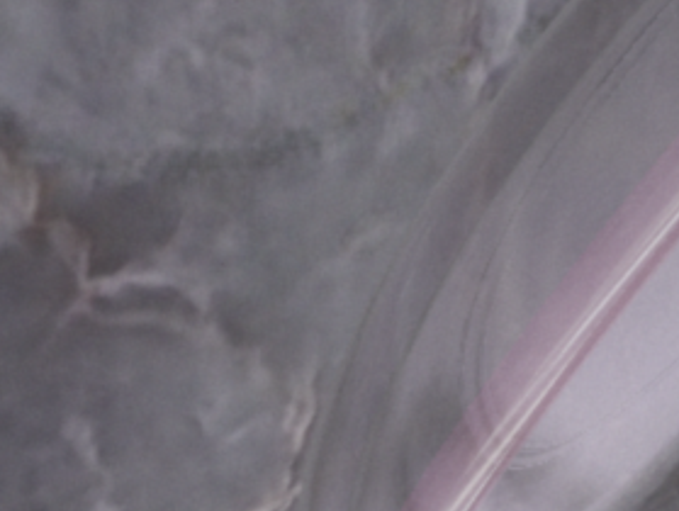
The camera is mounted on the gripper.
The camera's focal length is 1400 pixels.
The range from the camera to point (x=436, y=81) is 0.150 metres.
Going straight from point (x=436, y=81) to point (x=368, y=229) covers 0.022 metres.
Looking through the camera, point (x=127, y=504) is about 0.180 metres away.
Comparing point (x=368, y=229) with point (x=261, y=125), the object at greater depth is point (x=368, y=229).
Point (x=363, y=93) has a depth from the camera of 0.145 metres.
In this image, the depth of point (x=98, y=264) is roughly 0.141 metres.
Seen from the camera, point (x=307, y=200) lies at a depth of 0.153 metres.
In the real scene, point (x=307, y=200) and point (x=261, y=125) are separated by 0.016 metres, point to point.
